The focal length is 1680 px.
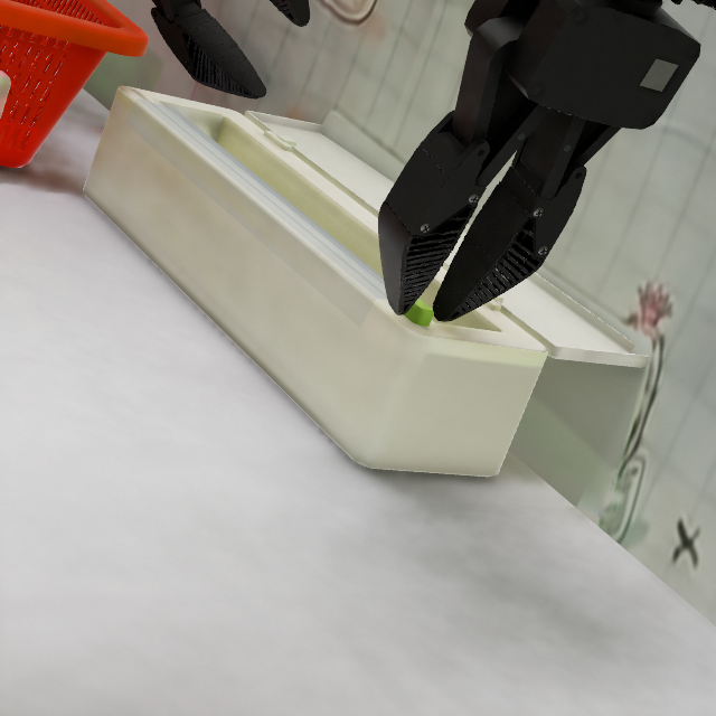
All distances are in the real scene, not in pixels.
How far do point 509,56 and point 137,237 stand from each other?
0.340 meters

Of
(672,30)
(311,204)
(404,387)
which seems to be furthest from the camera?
(311,204)

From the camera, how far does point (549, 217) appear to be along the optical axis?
2.481ft

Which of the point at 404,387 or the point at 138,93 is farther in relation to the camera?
the point at 138,93

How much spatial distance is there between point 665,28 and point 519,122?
7.1cm

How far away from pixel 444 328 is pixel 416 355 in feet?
0.084

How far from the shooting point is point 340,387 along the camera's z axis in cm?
80.0

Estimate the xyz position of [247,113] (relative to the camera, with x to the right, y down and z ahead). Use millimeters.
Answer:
(-69, -153, 1054)

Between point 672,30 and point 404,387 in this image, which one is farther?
point 404,387

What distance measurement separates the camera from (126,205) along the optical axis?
97.8 centimetres

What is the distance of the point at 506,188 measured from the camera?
76.2 centimetres

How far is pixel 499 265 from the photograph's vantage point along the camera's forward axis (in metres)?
0.764

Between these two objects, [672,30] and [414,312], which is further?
[414,312]

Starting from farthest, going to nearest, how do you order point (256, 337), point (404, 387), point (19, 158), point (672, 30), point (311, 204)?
point (19, 158), point (311, 204), point (256, 337), point (404, 387), point (672, 30)

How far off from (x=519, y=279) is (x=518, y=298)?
0.392 ft

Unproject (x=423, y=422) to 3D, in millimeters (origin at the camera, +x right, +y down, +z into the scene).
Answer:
(31, 30, 790)

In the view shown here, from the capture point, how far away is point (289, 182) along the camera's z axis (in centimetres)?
97.3

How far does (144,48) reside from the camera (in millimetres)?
992

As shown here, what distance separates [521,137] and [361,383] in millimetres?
145

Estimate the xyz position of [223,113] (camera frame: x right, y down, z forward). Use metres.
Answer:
(-0.083, -0.151, 1.036)

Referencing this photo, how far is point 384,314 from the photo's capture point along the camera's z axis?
780 millimetres

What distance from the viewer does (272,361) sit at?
846mm

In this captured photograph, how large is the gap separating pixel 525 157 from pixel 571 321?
157 mm
